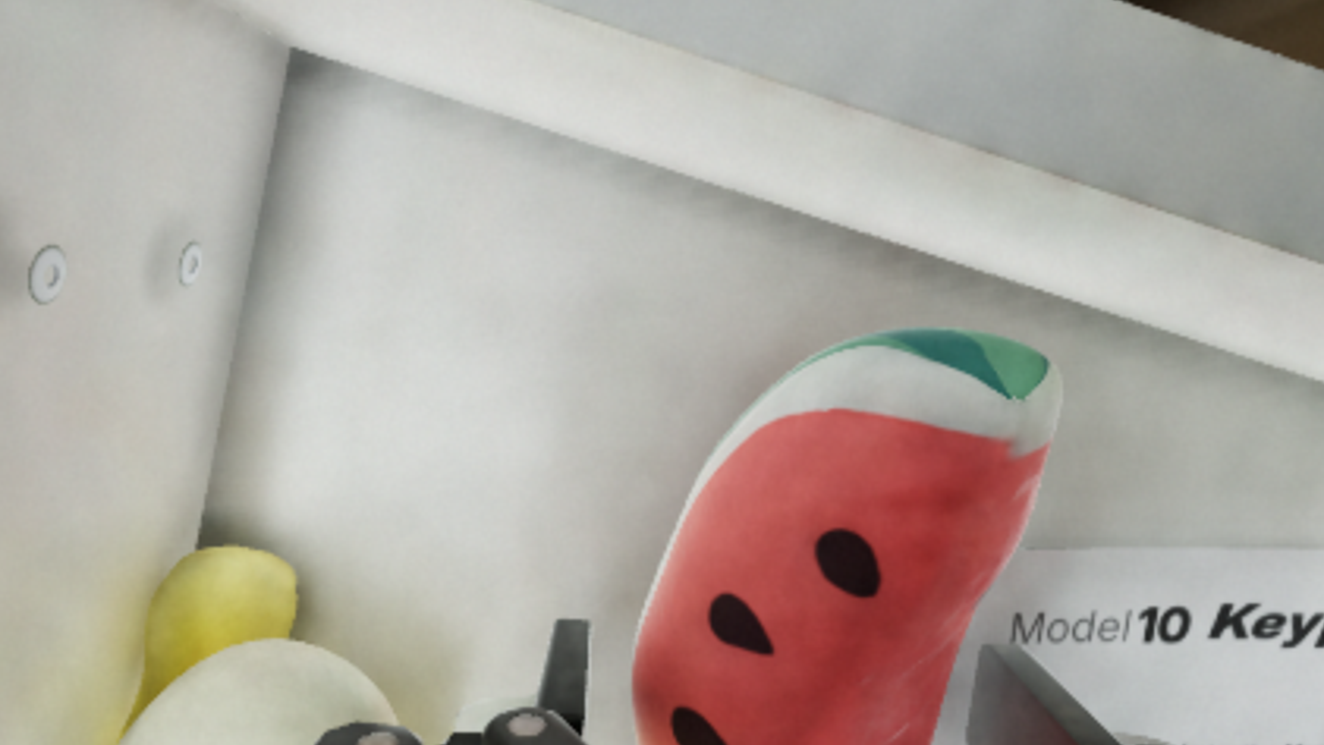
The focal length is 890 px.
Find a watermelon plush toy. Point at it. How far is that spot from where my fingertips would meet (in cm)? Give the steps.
Where the fingertips would meet: pixel (773, 662), depth ~ 16.9 cm
Watermelon plush toy: pixel (772, 733), depth ~ 13.0 cm
Forward = object depth - fingertip depth = 13.0 - 16.9 = -3.9 cm
Right of the fingertips ~ -0.8 cm
Down from the fingertips ~ 0.3 cm
Total distance = sqrt(forward**2 + right**2 + down**2) = sqrt((-3.9)**2 + (-0.8)**2 + 0.3**2) = 4.0 cm
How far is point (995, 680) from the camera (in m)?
0.15
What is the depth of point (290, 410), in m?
0.17
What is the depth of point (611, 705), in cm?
18.8
